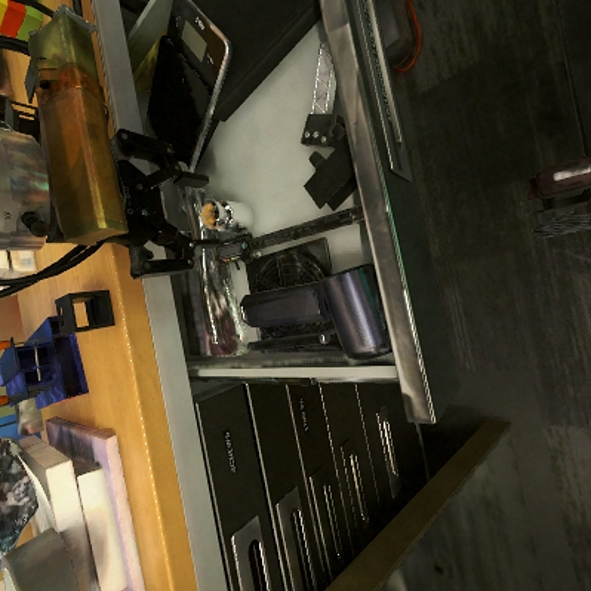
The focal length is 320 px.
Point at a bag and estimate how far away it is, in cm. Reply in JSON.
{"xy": [9, 496], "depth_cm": 45.0}
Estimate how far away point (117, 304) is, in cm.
38.3
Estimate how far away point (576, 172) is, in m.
0.186
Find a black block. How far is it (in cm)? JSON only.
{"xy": [101, 299], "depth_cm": 40.3}
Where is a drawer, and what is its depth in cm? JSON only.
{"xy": [316, 439], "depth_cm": 58.3}
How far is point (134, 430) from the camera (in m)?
0.389
